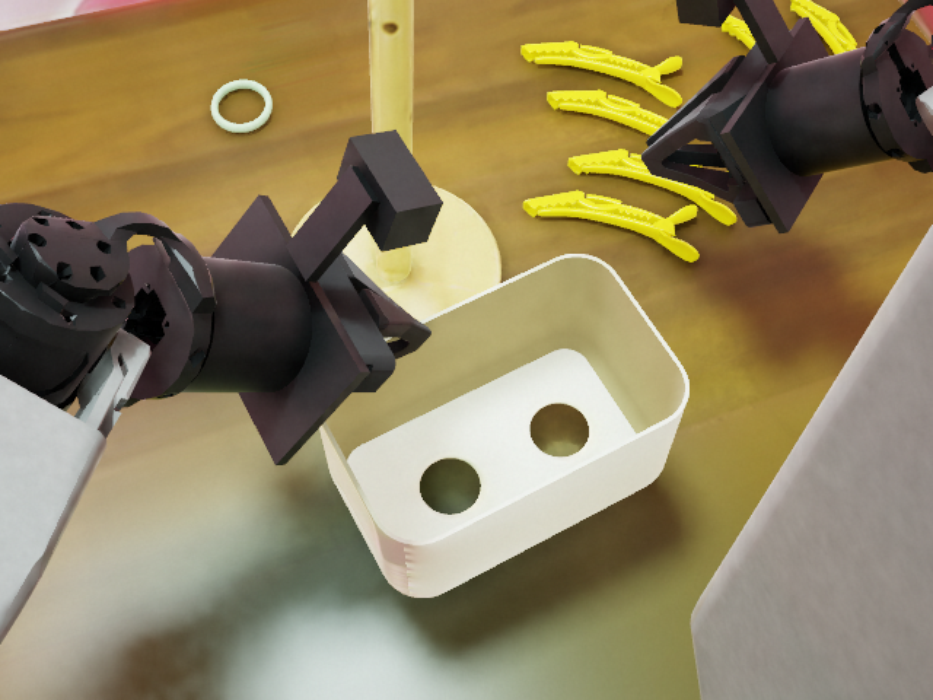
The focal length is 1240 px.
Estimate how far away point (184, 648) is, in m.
0.65
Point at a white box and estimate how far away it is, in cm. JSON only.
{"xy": [576, 333], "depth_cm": 70.4}
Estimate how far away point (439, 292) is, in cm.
75.9
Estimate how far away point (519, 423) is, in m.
0.69
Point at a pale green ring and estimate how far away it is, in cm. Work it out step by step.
Pixel: (254, 123)
Edges: (211, 106), (272, 106)
Size in pixels = 272 - 211 = 61 px
Actual size ≈ 4.0 cm
Depth = focal length × actual size / size in pixels = 1240 × 4.0 / 61 = 81.3 cm
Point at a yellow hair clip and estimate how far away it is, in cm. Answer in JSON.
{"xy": [617, 215], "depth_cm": 80.1}
